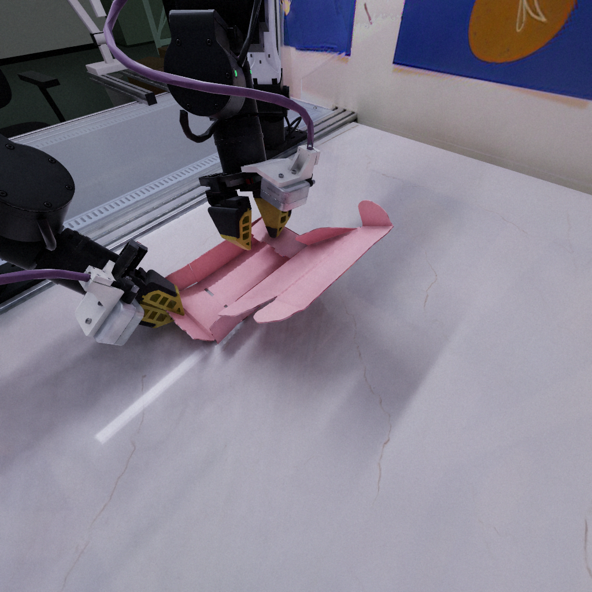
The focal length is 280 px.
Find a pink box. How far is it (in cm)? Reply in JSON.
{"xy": [211, 320], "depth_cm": 37.5}
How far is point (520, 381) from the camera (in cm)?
32.8
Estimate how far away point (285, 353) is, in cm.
35.2
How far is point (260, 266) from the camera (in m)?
0.443
